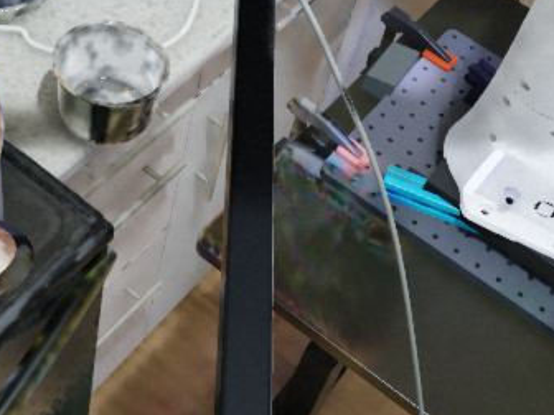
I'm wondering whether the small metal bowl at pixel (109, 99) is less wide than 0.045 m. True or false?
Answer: false
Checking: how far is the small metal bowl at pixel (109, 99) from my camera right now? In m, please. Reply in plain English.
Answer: About 1.003 m from the camera.
